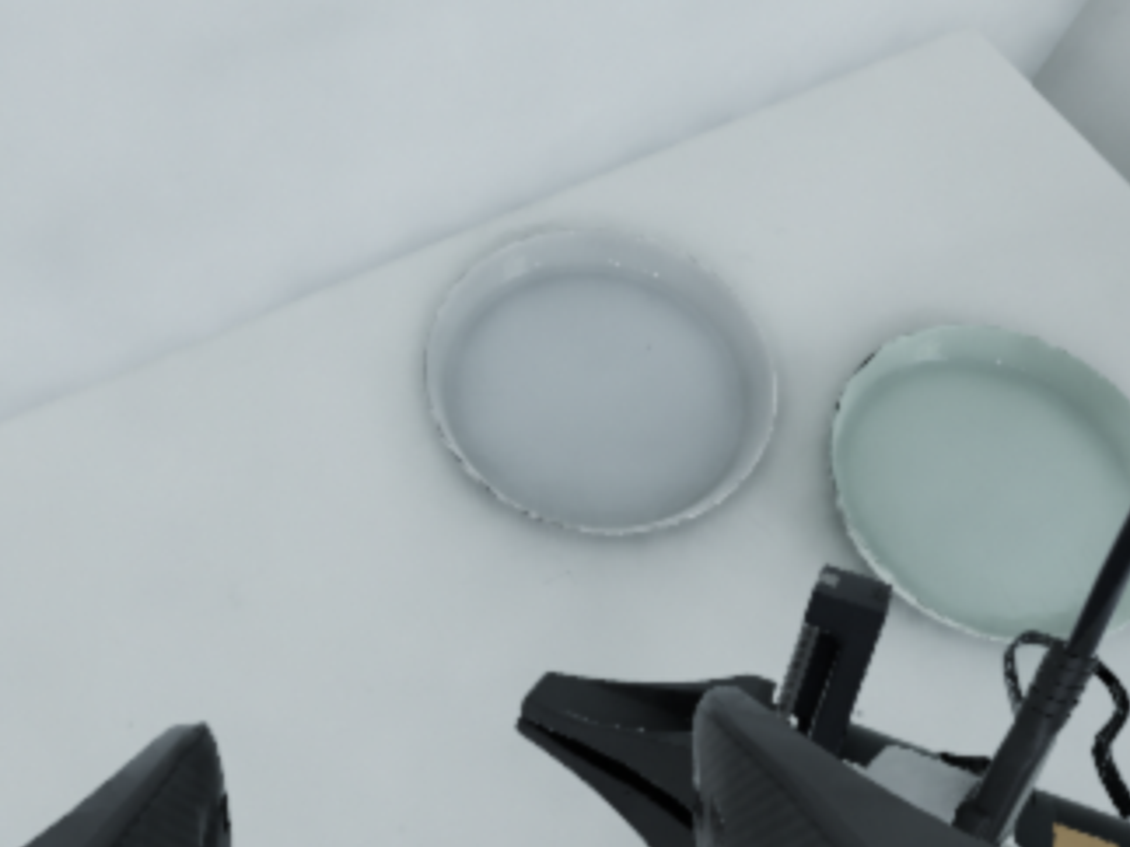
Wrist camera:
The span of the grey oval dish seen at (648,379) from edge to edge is 18.7 centimetres.
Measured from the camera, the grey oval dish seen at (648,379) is 52.0 centimetres away.
